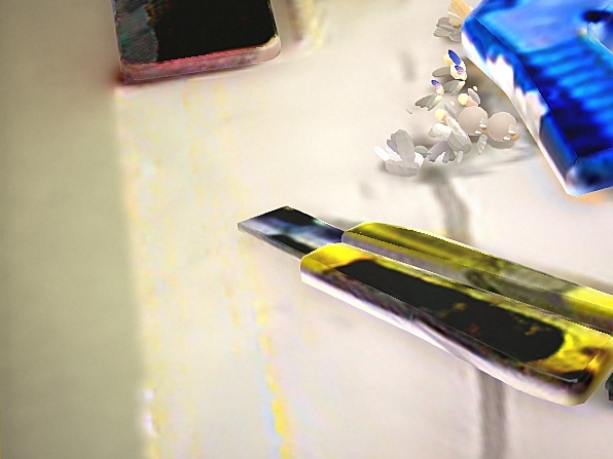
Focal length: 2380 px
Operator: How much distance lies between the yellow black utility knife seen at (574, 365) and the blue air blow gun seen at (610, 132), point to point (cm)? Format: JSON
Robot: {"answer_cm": 12.9}
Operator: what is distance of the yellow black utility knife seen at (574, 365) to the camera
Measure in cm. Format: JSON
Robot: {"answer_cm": 90.5}
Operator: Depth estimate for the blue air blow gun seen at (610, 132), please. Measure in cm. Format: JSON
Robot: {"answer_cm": 99.2}
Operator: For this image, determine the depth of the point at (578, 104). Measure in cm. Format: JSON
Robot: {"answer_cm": 100.6}
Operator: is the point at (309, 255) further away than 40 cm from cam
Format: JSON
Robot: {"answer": true}
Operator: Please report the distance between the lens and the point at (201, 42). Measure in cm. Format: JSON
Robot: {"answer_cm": 107.7}
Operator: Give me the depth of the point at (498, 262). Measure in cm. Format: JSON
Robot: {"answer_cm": 94.9}
